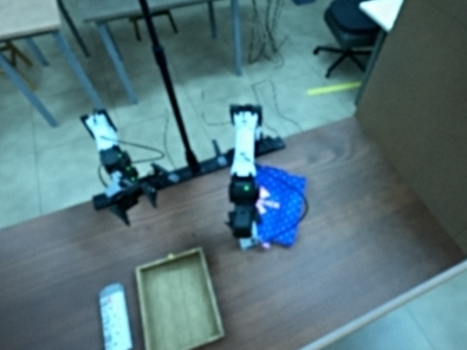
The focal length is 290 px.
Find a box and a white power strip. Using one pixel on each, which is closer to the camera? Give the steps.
Box: at (174, 291), depth ≈ 96.3 cm
White power strip: at (112, 347), depth ≈ 85.3 cm
Depths: 85.3 < 96.3
Closer to the camera: white power strip
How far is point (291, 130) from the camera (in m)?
2.370
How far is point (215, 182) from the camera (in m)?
1.199
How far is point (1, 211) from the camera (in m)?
1.891
